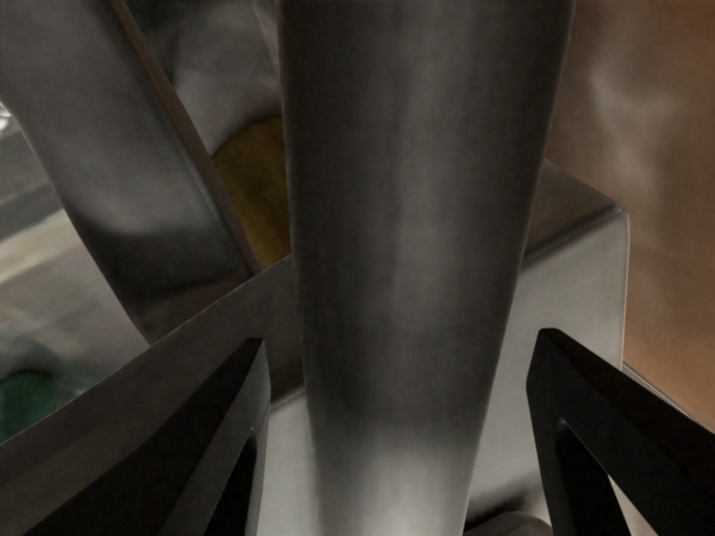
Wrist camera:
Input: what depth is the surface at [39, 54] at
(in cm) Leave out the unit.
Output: 11.3
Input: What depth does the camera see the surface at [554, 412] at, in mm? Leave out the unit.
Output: 84
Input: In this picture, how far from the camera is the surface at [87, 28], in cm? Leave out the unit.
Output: 10.6
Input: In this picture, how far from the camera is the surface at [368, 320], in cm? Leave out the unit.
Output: 7.2
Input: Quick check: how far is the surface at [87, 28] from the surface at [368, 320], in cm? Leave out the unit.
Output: 8.2
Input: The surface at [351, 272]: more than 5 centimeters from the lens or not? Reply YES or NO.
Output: YES
